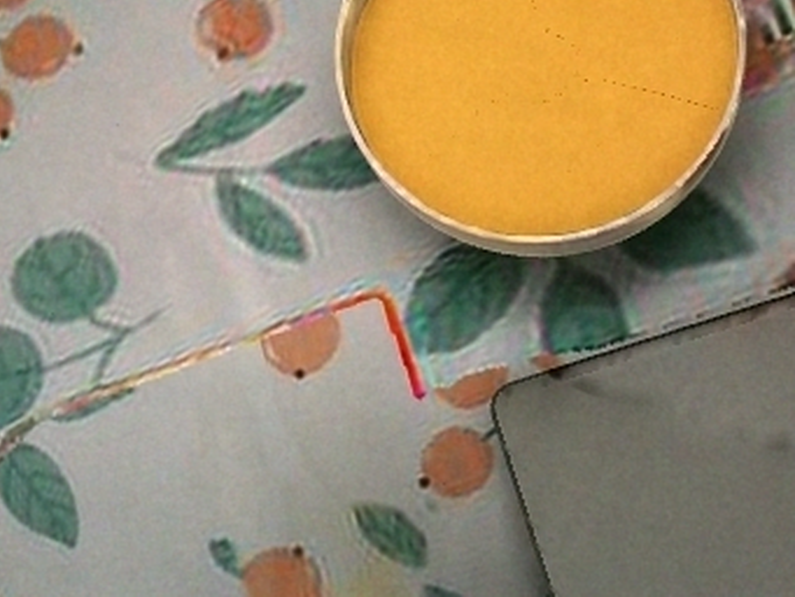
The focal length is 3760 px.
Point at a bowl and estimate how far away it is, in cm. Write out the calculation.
Location: (350, 22)
Opposite edges: (333, 57), (746, 57)
Apparent span = 746 − 333 = 413 px
Actual span ≈ 11.9 cm
Distance = focal length × actual span ÷ apparent span = 3760 × 11.9 ÷ 413 = 108.3 cm
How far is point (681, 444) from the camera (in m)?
1.081
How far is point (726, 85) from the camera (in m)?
1.079
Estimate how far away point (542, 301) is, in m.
1.115
